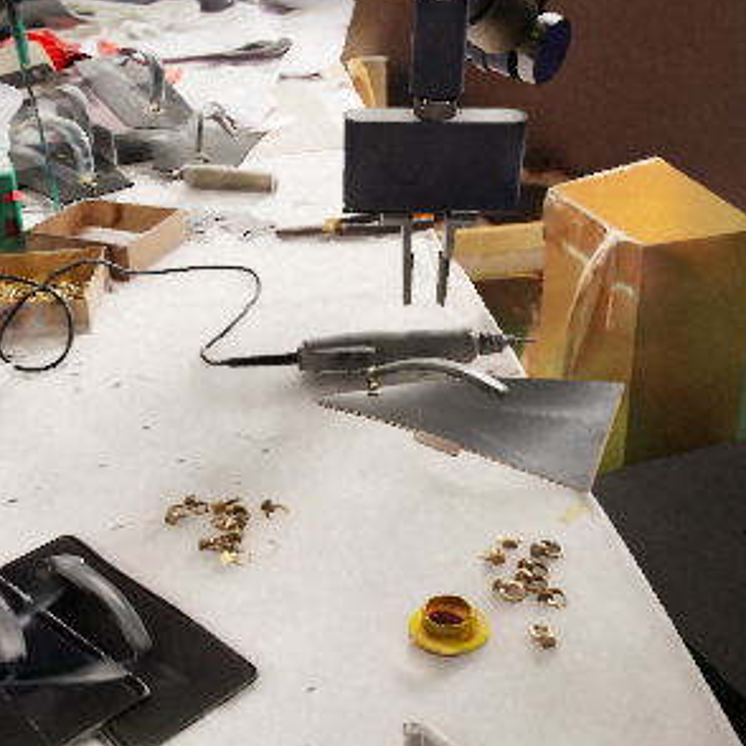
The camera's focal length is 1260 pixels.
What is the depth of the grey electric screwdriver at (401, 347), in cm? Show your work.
True span ≈ 22.4 cm
Endpoints: (297, 354), (535, 340)
Span in the image = √((535 − 297)² + (354 − 340)²) = 238 px
Depth = focal length × true span / span in the image = 1260 × 22.4 / 238 = 118.6 cm
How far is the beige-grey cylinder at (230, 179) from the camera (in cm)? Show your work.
True span ≈ 14.8 cm
Endpoints: (173, 176), (278, 182)
Span in the image = √((278 − 173)² + (182 − 176)²) = 105 px
Depth = focal length × true span / span in the image = 1260 × 14.8 / 105 = 177.6 cm
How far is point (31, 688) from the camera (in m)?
0.81
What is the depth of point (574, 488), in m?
0.98
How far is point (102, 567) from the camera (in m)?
0.93
